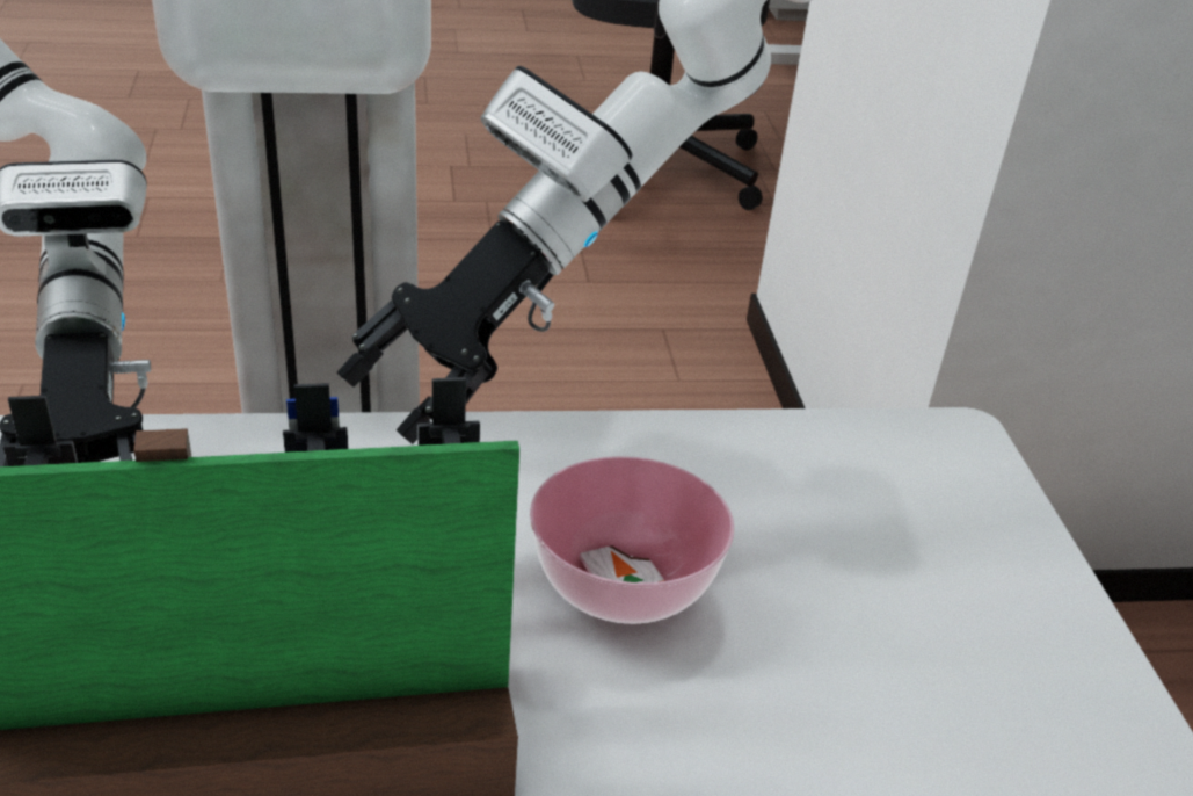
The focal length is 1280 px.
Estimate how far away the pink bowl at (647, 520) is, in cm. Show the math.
Physical size ~ 14.7 cm
Opposite edges: (534, 539), (732, 539)
Size in pixels = 732 - 534 = 198 px
Depth = focal length * physical size / size in pixels = 1280 * 14.7 / 198 = 95.0 cm
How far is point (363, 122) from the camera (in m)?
1.194
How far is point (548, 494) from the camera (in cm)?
96.7
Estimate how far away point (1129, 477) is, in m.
1.985
